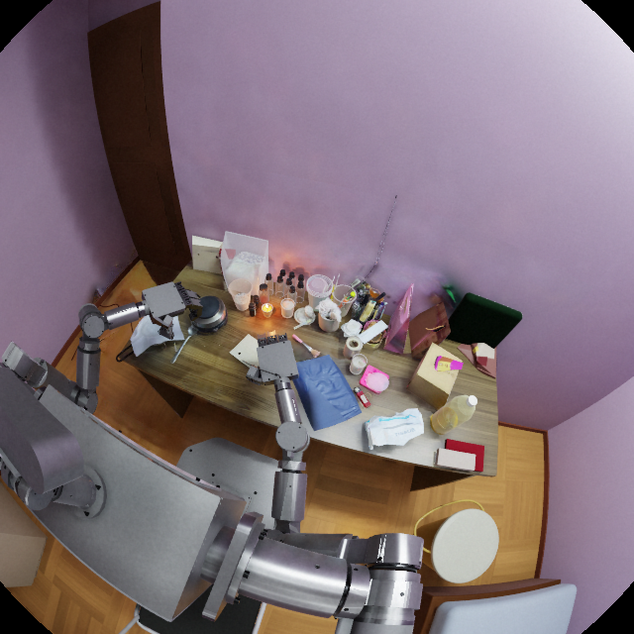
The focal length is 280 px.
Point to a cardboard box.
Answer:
(425, 373)

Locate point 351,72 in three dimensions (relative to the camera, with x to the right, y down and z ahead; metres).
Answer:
(0.087, -0.623, 0.534)

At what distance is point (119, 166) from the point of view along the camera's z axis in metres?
1.501

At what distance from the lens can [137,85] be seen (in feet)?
3.341

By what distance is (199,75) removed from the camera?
0.597 metres

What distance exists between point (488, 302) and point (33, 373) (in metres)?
1.378

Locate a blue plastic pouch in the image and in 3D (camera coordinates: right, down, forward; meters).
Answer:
(320, 386), at (0.012, 0.233, 0.928)

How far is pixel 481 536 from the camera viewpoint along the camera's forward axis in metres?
0.858

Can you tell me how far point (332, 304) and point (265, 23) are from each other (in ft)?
3.137

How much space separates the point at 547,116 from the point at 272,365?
1.004 metres

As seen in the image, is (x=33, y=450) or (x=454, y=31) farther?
(x=454, y=31)

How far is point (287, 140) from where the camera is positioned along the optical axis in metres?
0.730

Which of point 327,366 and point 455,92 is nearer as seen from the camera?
point 455,92

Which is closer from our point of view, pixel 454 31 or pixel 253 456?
pixel 454 31

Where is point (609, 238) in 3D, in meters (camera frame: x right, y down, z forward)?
(0.980, -0.264, 0.561)

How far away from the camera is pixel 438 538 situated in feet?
2.863

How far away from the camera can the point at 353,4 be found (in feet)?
1.246

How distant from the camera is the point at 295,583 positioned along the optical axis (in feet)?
0.738

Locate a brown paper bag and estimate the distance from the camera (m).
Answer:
(436,332), 0.994 m

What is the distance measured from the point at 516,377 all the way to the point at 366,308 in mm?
972
